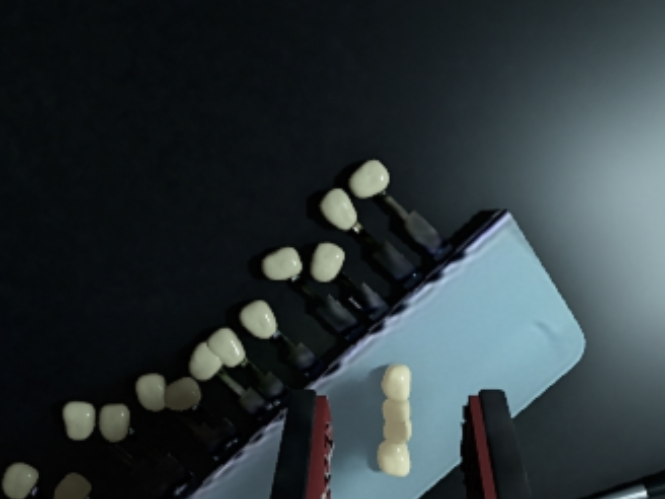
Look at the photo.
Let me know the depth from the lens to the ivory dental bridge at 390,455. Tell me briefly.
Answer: Around 15.7 cm.
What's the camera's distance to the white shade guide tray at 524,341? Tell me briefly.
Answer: Maybe 16.0 cm.
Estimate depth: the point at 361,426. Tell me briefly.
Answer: 16.4 cm from the camera.
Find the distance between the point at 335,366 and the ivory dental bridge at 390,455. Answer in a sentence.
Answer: The distance is about 2.7 cm.
